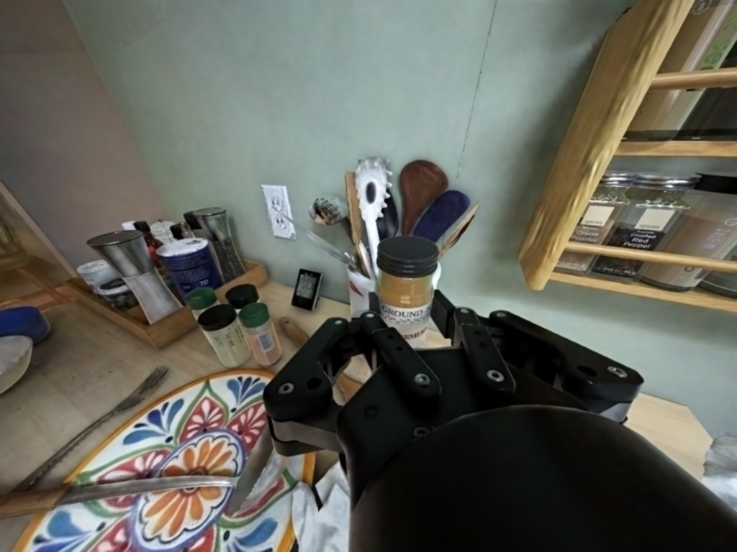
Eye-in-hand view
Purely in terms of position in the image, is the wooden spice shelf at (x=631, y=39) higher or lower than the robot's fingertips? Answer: higher
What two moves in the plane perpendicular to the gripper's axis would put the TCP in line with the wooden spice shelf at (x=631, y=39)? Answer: 16.6 centimeters right, 18.9 centimeters up
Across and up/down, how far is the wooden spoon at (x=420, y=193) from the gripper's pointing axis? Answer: 6.0 centimeters right, 9.2 centimeters up
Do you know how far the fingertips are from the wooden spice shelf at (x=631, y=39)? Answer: 25.4 centimeters
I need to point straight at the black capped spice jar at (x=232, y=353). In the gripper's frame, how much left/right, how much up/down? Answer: 24.7 centimeters left, 15.7 centimeters down
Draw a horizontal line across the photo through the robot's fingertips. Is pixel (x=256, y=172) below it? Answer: no
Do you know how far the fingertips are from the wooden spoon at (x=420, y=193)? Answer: 22.2 centimeters
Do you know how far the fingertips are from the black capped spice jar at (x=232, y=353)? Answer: 32.8 centimeters
